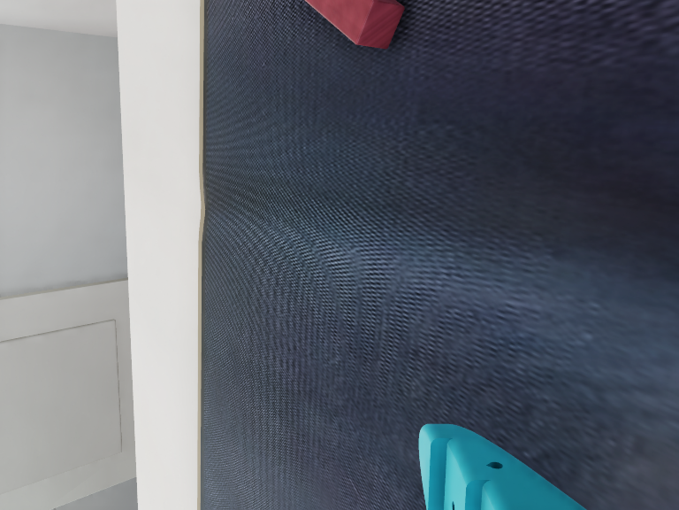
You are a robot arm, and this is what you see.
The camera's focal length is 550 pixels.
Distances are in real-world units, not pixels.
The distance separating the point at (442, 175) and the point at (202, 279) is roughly 143mm.
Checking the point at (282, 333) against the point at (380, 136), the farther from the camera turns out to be the point at (282, 333).
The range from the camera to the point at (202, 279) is 243mm.
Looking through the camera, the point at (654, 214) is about 97mm away.
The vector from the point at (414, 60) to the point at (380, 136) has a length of 21mm.
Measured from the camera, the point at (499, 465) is 60mm away.
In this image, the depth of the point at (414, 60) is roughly 135mm.
